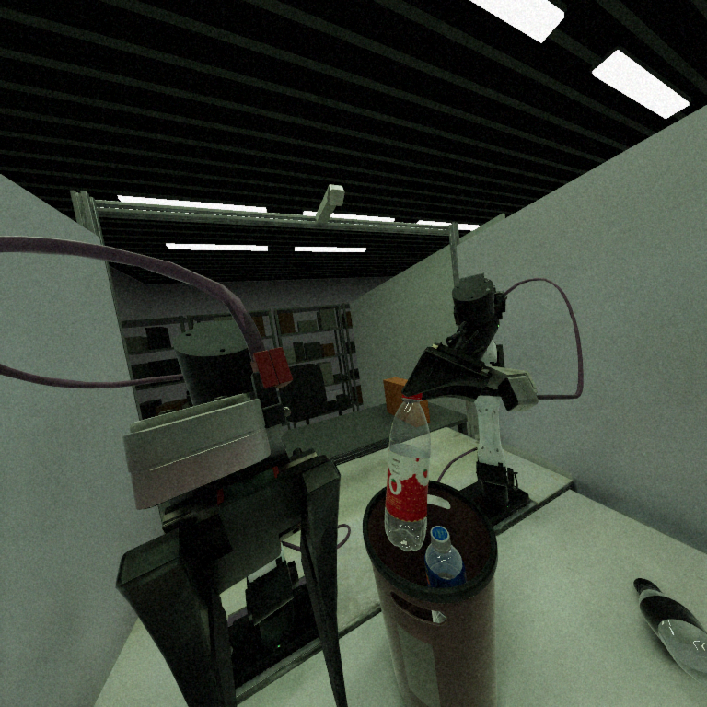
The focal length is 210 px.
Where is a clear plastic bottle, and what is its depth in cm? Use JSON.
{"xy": [682, 641], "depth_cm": 30.4}
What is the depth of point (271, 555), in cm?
15.8
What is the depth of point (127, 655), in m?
0.41
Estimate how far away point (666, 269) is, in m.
0.47
